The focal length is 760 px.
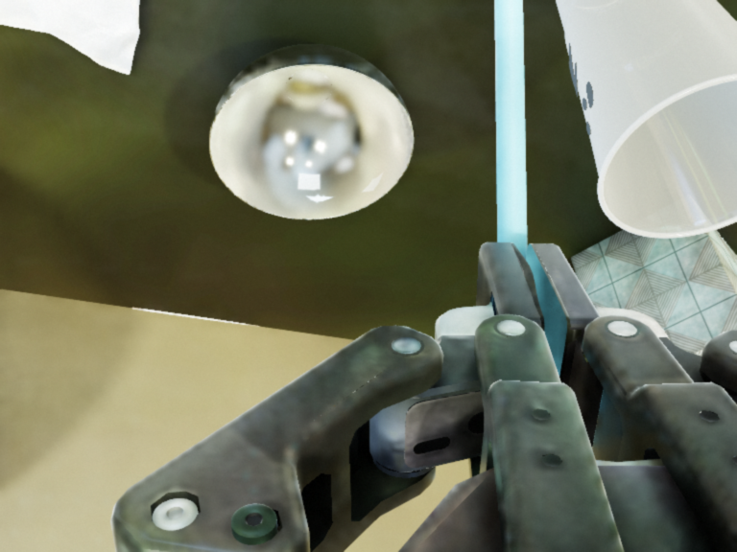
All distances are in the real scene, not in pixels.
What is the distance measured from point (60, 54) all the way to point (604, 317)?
1.395ft

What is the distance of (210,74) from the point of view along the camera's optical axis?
0.48 meters

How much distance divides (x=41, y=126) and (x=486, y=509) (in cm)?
48.6

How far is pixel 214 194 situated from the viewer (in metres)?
0.56

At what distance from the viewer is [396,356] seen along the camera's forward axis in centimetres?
12.1

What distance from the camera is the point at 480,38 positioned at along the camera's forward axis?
481mm

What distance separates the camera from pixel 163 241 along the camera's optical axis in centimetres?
60.0

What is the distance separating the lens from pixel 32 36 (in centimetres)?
45.2

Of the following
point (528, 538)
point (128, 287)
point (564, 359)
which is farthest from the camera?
point (128, 287)

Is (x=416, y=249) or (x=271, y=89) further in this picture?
(x=416, y=249)

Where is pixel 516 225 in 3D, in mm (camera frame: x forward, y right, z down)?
(175, 34, -12)

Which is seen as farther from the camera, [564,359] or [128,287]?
[128,287]

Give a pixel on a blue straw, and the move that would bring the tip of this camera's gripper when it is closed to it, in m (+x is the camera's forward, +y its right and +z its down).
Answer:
[508,190], offset (0.002, -0.001, -0.022)

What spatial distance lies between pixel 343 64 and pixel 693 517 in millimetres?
360

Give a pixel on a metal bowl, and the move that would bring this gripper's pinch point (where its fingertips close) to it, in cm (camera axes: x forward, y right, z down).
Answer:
(273, 132), offset (33.4, -9.7, -9.7)

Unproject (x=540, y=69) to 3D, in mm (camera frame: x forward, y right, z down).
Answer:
(503, 114, -136)

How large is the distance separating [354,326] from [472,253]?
0.14 m

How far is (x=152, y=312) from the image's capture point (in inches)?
26.69

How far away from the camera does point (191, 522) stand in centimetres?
8.7
